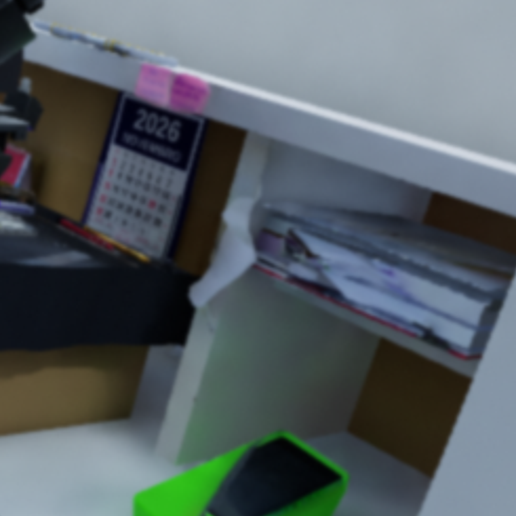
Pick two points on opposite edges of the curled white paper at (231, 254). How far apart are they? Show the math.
Physical size: about 10.1 cm
Opposite edges: (212, 298), (260, 188)
Apparent size = sqrt((260 - 212)^2 + (298 - 188)^2) = 120 px
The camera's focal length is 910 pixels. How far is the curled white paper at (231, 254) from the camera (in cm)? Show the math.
Distance from the camera = focal length * physical size / apparent size = 910 * 10.1 / 120 = 76.6 cm
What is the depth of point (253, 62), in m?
1.211
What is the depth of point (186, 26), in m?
1.289
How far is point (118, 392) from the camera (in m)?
0.902
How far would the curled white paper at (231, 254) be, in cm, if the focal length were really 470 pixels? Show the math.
Distance from the camera = focal length * physical size / apparent size = 470 * 10.1 / 120 = 39.6 cm
